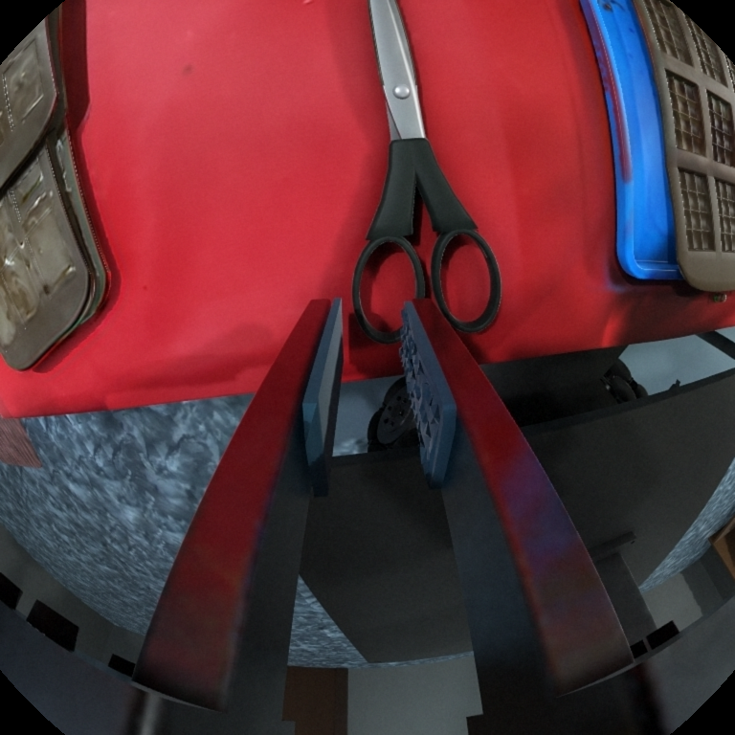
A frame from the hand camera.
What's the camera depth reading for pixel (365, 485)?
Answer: Approx. 19.5 cm.
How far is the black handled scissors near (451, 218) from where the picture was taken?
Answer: Approx. 9.0 cm.
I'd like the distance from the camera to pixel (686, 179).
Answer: Approx. 7.7 cm.
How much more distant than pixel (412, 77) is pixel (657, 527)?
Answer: Approx. 20.0 cm.
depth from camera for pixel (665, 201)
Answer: Approx. 8.5 cm.
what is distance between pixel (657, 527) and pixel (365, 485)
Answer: Approx. 41.2 cm.
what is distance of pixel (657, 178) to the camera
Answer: Approx. 8.1 cm.
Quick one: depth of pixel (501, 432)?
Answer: Approx. 3.9 cm.
